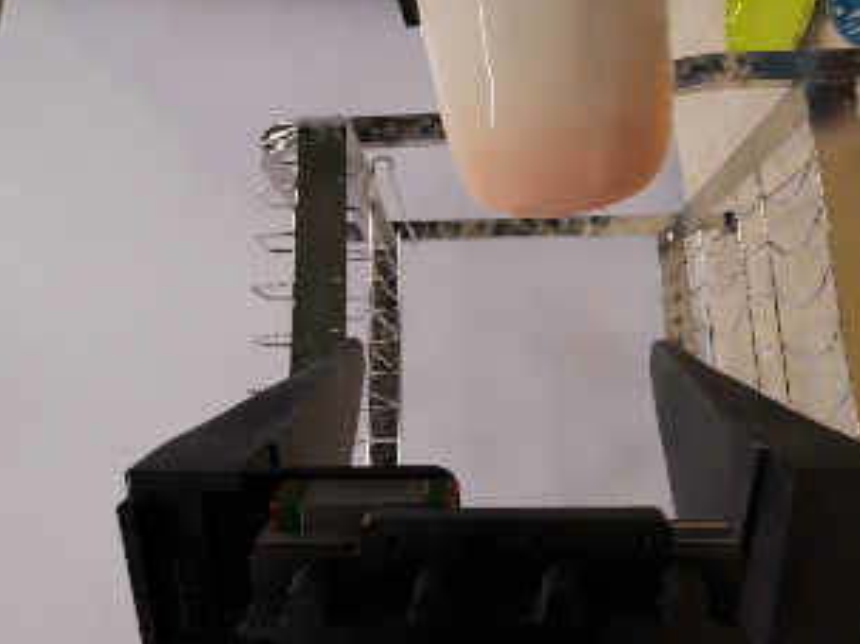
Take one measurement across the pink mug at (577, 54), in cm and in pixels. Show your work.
Actual size ≈ 7.8 cm
Opposite edges: (434, 83), (669, 36)
Apparent size = sqrt((669 - 434)^2 + (83 - 36)^2) = 240 px
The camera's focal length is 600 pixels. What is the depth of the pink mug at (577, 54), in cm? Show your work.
Distance from the camera = focal length * actual size / apparent size = 600 * 7.8 / 240 = 19.5 cm
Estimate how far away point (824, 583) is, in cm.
11.3
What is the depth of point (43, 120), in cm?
79.7
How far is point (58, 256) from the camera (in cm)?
74.6
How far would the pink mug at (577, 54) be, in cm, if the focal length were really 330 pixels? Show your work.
Distance from the camera = focal length * actual size / apparent size = 330 * 7.8 / 240 = 10.7 cm
